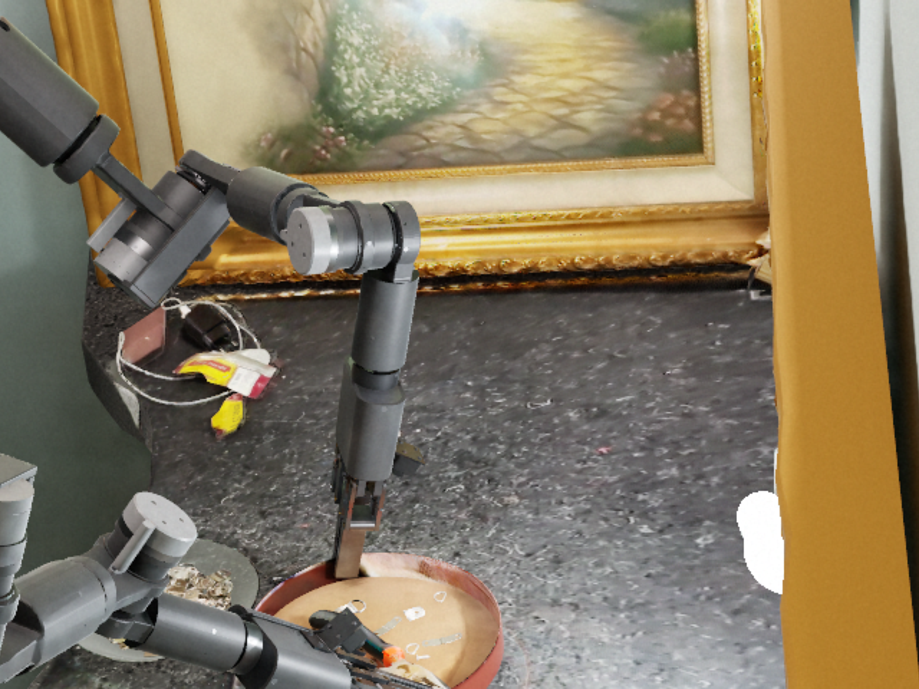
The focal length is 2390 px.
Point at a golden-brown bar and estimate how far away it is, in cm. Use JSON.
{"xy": [822, 373], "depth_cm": 90.2}
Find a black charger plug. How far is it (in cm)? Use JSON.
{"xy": [210, 336], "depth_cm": 260.2}
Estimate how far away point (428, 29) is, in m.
2.559
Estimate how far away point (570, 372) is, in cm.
251.0
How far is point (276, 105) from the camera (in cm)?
263.4
